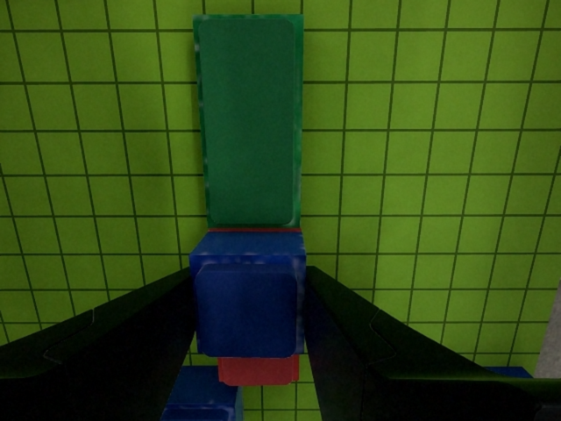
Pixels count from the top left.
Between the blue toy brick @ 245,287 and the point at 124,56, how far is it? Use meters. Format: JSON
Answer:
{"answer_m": 0.09}
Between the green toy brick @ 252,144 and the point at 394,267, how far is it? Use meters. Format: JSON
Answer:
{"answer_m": 0.08}
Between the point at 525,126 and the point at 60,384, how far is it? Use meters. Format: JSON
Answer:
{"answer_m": 0.14}
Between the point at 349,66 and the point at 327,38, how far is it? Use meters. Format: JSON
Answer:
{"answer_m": 0.01}
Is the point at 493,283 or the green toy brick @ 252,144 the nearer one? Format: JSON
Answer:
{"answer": "green toy brick @ 252,144"}
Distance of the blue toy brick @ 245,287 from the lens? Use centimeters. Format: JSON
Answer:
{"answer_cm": 7}
